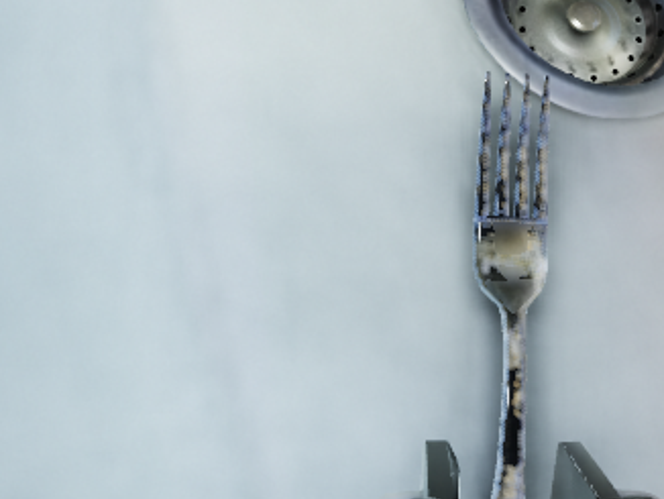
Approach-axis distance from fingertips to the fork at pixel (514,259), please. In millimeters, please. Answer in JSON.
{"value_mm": 49}

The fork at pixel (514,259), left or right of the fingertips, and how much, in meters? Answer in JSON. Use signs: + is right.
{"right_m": 0.010}

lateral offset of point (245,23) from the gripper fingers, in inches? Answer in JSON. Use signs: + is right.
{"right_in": -3.5}

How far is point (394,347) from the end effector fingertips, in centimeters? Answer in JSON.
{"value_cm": 5.9}

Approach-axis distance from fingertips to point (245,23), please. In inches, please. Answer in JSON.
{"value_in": 3.1}

